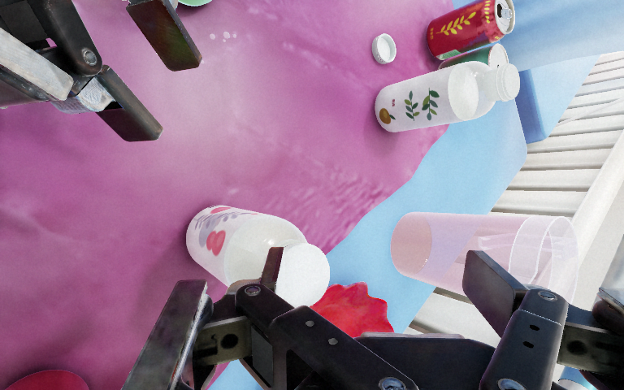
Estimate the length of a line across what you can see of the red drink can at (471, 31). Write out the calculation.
True size ≈ 6.4 cm
Endpoints: (463, 5), (477, 47)
Size in the image = sqrt((477 - 463)^2 + (47 - 5)^2) = 44 px
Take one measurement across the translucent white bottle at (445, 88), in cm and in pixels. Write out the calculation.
True size ≈ 6.6 cm
Endpoints: (441, 69), (454, 122)
Size in the image = sqrt((454 - 441)^2 + (122 - 69)^2) = 55 px
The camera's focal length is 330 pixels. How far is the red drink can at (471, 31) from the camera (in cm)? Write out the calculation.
Depth = focal length * true size / size in the image = 330 * 6.4 / 44 = 48.0 cm
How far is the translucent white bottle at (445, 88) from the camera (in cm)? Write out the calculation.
Depth = focal length * true size / size in the image = 330 * 6.6 / 55 = 39.6 cm
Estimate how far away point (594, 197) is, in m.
0.619
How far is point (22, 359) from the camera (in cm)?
26.1
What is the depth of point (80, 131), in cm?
27.9
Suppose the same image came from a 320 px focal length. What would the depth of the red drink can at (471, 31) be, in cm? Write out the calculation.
Depth = focal length * true size / size in the image = 320 * 6.4 / 44 = 46.5 cm
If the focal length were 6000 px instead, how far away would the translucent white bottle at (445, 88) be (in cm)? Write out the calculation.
Depth = focal length * true size / size in the image = 6000 * 6.6 / 55 = 720.0 cm
